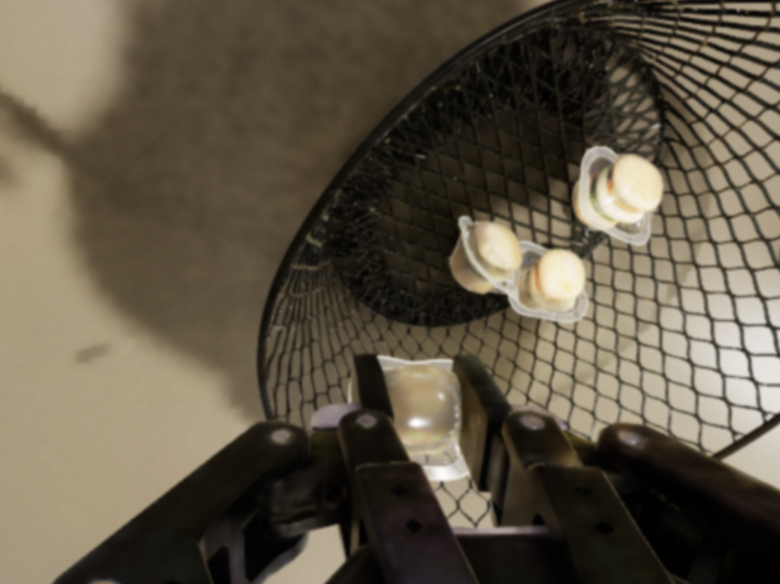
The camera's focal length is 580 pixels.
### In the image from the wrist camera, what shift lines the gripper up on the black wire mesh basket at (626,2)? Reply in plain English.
Needs 0.047 metres right and 0.100 metres up to point at the black wire mesh basket at (626,2).

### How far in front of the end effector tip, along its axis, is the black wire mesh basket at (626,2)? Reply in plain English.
The black wire mesh basket at (626,2): 0.005 metres.

